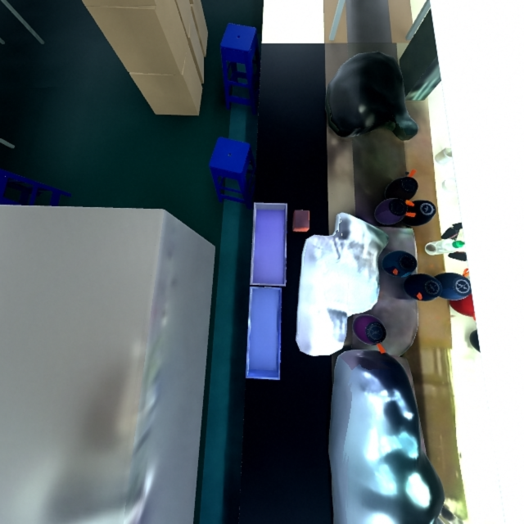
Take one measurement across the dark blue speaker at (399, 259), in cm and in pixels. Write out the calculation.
Real size ≈ 12.4 cm
Edge pixels: (399, 250), (399, 276)
Size in the image = 276 - 250 = 26 px
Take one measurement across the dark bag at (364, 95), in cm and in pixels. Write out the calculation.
Real size ≈ 45.7 cm
Edge pixels: (325, 95), (405, 95)
Size in the image = 405 - 325 = 80 px
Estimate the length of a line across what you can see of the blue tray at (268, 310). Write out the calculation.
Real size ≈ 16.0 cm
Edge pixels: (248, 332), (280, 333)
Size in the image = sqrt((280 - 248)^2 + (333 - 332)^2) = 32 px
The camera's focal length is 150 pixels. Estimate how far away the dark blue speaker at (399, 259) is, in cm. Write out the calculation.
Depth = focal length * real size / size in the image = 150 * 12.4 / 26 = 71.5 cm
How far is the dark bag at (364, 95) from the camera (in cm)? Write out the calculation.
Depth = focal length * real size / size in the image = 150 * 45.7 / 80 = 85.7 cm
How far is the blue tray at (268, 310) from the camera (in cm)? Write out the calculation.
Depth = focal length * real size / size in the image = 150 * 16.0 / 32 = 75.0 cm
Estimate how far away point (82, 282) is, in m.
0.814
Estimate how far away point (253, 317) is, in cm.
78.7
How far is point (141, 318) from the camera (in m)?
0.782
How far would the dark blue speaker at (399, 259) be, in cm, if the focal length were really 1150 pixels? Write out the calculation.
Depth = focal length * real size / size in the image = 1150 * 12.4 / 26 = 548.5 cm
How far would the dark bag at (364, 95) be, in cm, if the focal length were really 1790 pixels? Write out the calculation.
Depth = focal length * real size / size in the image = 1790 * 45.7 / 80 = 1022.5 cm
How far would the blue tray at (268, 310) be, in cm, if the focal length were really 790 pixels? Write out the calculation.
Depth = focal length * real size / size in the image = 790 * 16.0 / 32 = 395.0 cm
